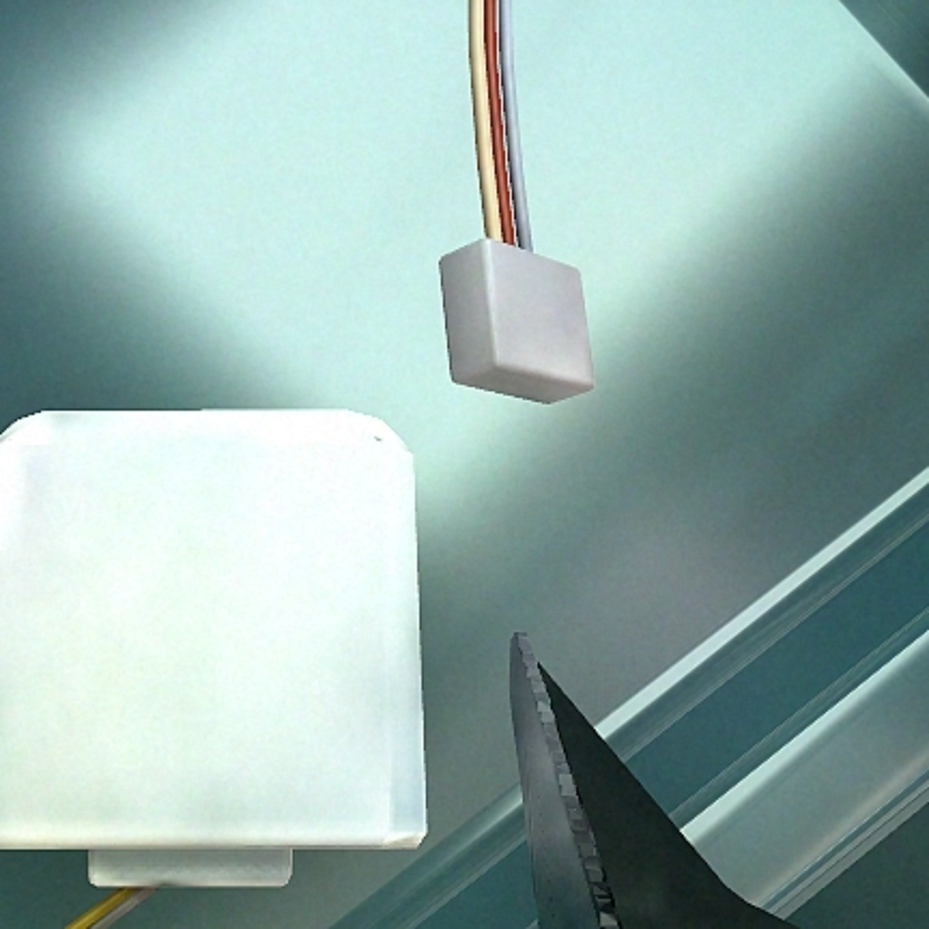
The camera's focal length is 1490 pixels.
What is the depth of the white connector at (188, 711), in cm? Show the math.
Real size ≈ 3.1 cm
Edge pixels: (188, 411), (188, 885)
Size in pixels = 885 − 411 = 474 px
Depth = focal length × real size ÷ size in pixels = 1490 × 3.1 ÷ 474 = 9.7 cm
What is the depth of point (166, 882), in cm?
9.5
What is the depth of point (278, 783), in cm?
9.3
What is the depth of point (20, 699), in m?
0.095
